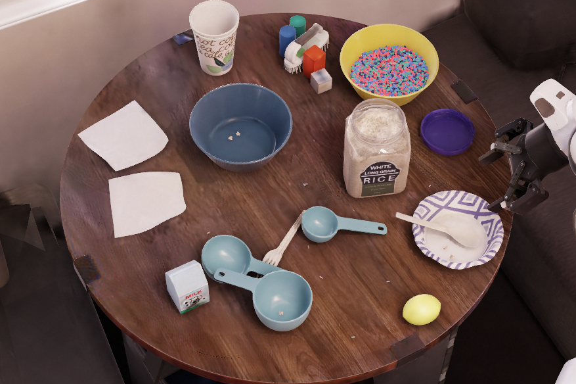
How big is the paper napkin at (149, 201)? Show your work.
Real size ~ 12.2 cm
Edge pixels: (110, 208), (183, 195)
Size in pixels = sqrt((183 - 110)**2 + (208 - 195)**2) = 74 px
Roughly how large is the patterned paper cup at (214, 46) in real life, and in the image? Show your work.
Real size ~ 14.0 cm
Edge pixels: (214, 0), (214, 75)
Size in pixels = 75 - 0 = 75 px
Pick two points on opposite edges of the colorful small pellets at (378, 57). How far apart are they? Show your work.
Real size ~ 5.2 cm
Edge pixels: (361, 62), (388, 55)
Size in pixels = sqrt((388 - 361)**2 + (62 - 55)**2) = 28 px
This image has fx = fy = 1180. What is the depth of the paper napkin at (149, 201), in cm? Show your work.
Distance = focal length * real size / size in pixels = 1180 * 12.2 / 74 = 194.5 cm
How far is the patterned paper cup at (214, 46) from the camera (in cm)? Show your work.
Distance = focal length * real size / size in pixels = 1180 * 14.0 / 75 = 220.3 cm
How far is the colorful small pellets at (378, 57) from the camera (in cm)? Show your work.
Distance = focal length * real size / size in pixels = 1180 * 5.2 / 28 = 219.1 cm
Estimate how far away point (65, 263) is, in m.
2.678
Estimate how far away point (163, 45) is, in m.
2.206
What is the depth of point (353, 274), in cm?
189.5
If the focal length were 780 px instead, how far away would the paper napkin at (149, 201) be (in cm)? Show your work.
Distance = focal length * real size / size in pixels = 780 * 12.2 / 74 = 128.6 cm
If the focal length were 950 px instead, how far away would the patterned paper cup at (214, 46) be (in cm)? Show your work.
Distance = focal length * real size / size in pixels = 950 * 14.0 / 75 = 177.3 cm
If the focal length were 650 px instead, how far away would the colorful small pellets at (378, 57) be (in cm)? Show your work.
Distance = focal length * real size / size in pixels = 650 * 5.2 / 28 = 120.7 cm
